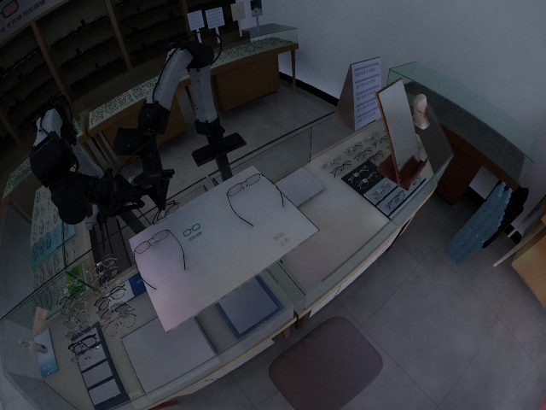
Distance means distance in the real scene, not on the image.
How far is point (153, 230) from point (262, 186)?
1.236ft

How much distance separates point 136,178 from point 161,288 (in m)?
0.30

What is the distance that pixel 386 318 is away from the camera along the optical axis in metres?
1.30

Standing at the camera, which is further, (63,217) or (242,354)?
(242,354)

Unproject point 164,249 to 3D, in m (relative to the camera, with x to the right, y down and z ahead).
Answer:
(-0.321, 0.132, 0.665)

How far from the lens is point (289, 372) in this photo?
0.73 m

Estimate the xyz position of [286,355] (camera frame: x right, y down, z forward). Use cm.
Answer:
(4.8, 54.5, 77.0)

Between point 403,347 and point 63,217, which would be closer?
point 63,217

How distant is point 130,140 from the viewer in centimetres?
50.6

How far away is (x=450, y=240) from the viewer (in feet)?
5.11

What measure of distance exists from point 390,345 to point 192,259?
4.235 feet

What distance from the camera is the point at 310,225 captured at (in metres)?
0.68

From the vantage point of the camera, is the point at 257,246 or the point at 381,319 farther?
the point at 381,319

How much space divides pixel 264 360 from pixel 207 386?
38.5 cm

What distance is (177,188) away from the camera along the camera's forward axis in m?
2.09

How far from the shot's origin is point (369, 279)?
147.1 cm

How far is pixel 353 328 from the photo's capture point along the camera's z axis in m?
0.81
